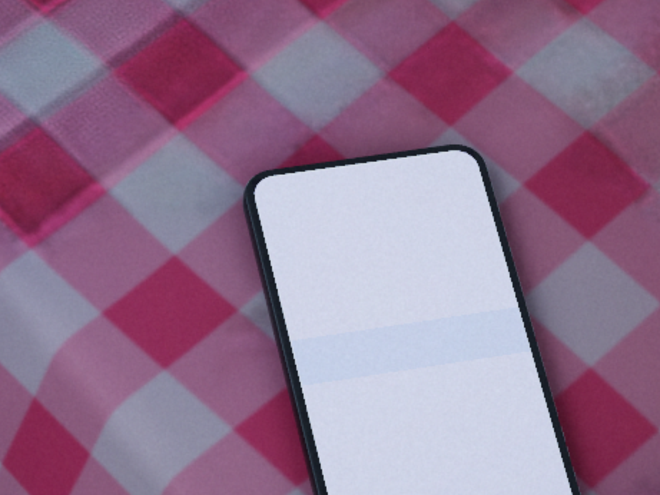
> distance from camera to the spot at (86, 427) (cm)? Roughly is fine.
Around 110 cm.
> Give me the range from the camera to the spot at (120, 95). Measure in cm. Roughly is fine.
Around 115 cm.
> Need depth of the smartphone at (430, 445) from the camera. Measure in cm. Roughly is fine.
Around 108 cm.
> Does the spot at (245, 272) fall at a range of less than 200 cm from the camera?
Yes.
